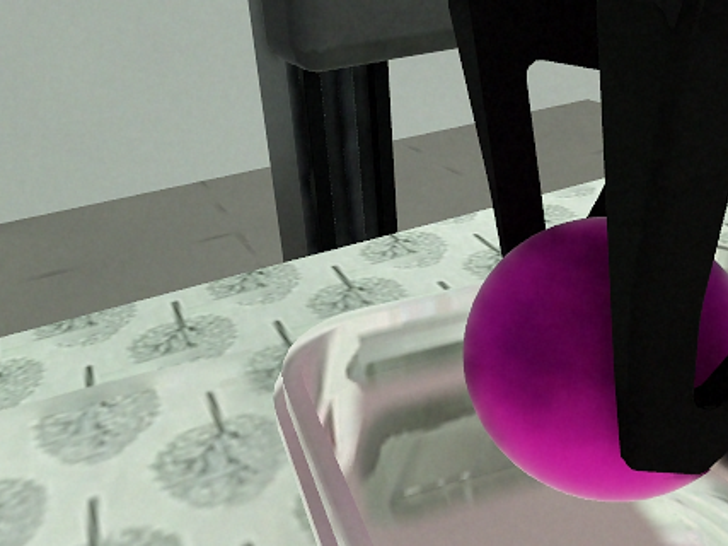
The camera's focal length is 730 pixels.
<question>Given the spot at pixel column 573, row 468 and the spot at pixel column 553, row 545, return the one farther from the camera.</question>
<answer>the spot at pixel column 553, row 545</answer>
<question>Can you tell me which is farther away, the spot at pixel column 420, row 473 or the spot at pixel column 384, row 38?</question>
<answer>the spot at pixel column 384, row 38</answer>
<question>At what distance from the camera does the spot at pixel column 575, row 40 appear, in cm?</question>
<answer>15.2 cm</answer>
